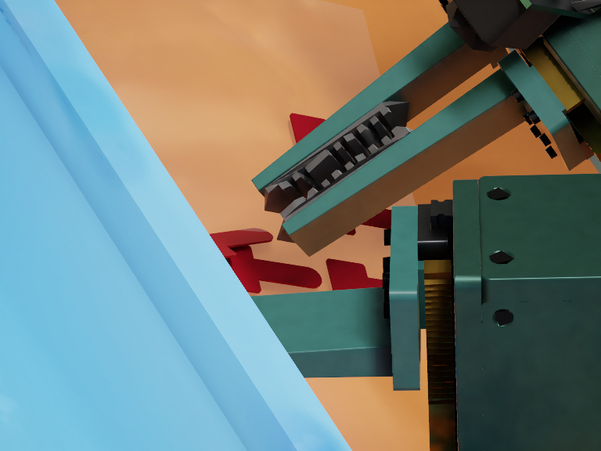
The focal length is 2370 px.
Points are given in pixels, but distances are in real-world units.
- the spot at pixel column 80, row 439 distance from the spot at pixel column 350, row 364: 23.4 centimetres
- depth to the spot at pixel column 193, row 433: 30.9 centimetres
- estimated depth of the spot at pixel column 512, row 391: 52.2 centimetres
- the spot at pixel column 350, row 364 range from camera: 53.2 centimetres
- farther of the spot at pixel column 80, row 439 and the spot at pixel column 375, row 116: the spot at pixel column 375, row 116
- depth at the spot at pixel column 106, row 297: 31.7 centimetres
